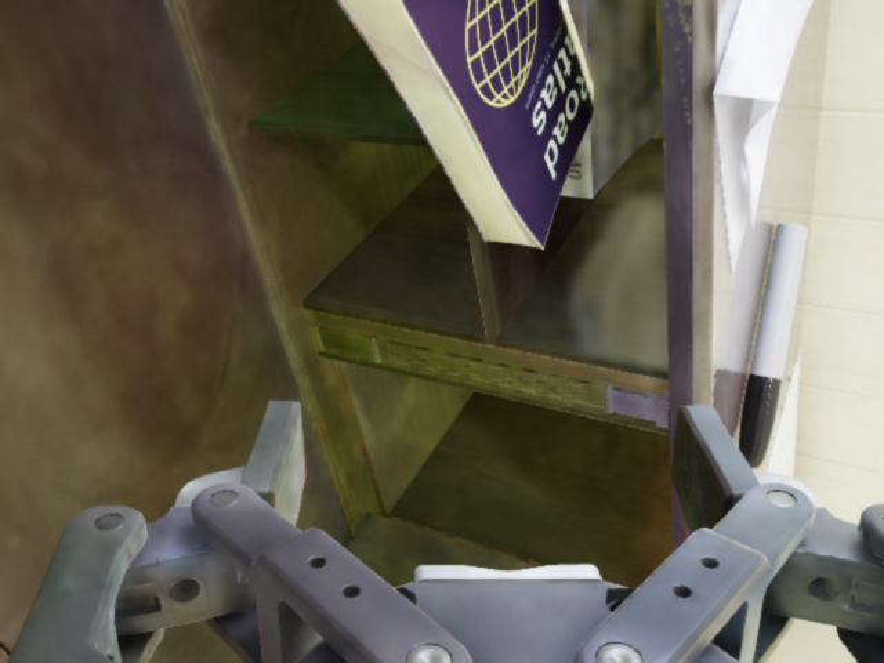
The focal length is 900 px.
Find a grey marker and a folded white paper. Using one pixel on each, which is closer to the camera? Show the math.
Grey marker: pixel (770, 319), depth ≈ 50.4 cm
Folded white paper: pixel (764, 51), depth ≈ 34.3 cm
Comparison: 34.3 < 50.4
Answer: folded white paper
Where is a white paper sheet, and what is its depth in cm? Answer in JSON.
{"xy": [781, 464], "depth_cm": 71.7}
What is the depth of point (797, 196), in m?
0.567
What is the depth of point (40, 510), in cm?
41.3
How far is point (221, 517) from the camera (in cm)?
15.7
